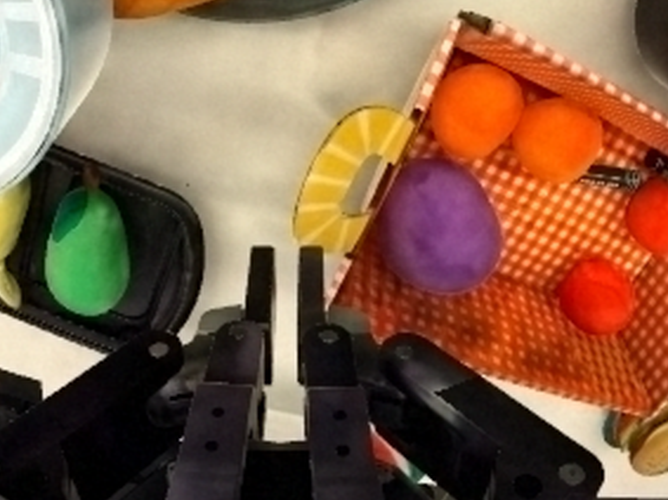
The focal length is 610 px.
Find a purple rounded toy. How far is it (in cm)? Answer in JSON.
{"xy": [449, 211], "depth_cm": 32.6}
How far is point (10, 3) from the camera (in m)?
0.181
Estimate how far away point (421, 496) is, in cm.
10.4
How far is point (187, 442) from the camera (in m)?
0.104
